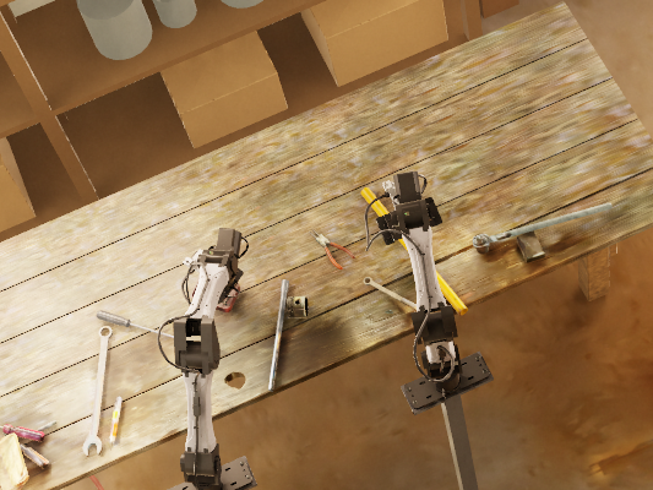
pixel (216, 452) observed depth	3.77 m.
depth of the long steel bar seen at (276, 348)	4.01 m.
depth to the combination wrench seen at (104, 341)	4.10 m.
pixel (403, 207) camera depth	3.53 m.
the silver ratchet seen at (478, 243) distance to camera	4.03 m.
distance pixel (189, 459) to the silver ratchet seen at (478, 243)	0.90 m.
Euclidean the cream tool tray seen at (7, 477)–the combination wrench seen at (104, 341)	0.41 m.
